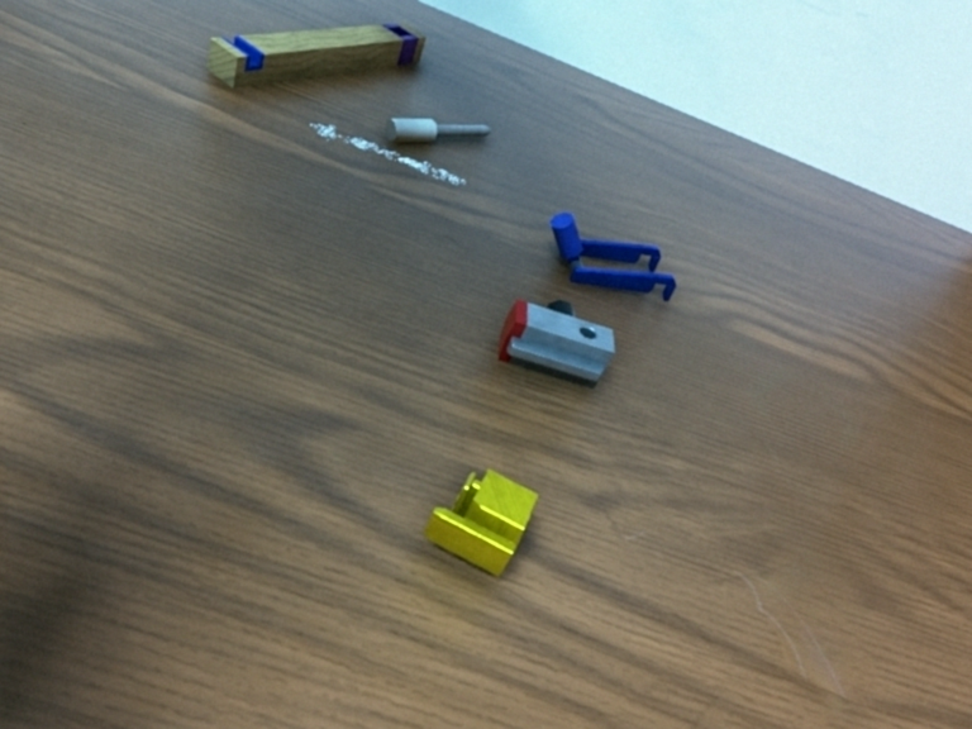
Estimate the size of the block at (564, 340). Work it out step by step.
True size ≈ 5.1 cm
Edge pixels: (505, 322), (612, 355)
Apparent size = √((612 - 505)² + (355 - 322)²) = 112 px
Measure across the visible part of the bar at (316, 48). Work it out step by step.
True size ≈ 3.2 cm
Edge pixels: (315, 30), (318, 75)
Apparent size = √((318 - 315)² + (75 - 30)²) = 45 px
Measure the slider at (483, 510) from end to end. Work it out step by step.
True size ≈ 3.1 cm
Edge pixels: (460, 556), (502, 476)
Apparent size = √((502 - 460)² + (556 - 476)²) = 90 px
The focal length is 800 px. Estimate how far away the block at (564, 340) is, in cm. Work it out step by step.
Distance from the camera = focal length · true size / apparent size = 800 · 5.1 / 112 = 36.4 cm
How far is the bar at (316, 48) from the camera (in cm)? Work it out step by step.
Distance from the camera = focal length · true size / apparent size = 800 · 3.2 / 45 = 56.9 cm
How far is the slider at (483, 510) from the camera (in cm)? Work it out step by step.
Distance from the camera = focal length · true size / apparent size = 800 · 3.1 / 90 = 27.6 cm
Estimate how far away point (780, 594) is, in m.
0.320
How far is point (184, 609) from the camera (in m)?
0.234
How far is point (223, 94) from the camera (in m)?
0.474
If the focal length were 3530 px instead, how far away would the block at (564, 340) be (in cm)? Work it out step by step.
Distance from the camera = focal length · true size / apparent size = 3530 · 5.1 / 112 = 160.7 cm
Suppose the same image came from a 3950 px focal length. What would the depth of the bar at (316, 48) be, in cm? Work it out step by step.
Distance from the camera = focal length · true size / apparent size = 3950 · 3.2 / 45 = 280.9 cm
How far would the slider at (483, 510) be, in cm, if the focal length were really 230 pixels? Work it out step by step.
Distance from the camera = focal length · true size / apparent size = 230 · 3.1 / 90 = 7.9 cm
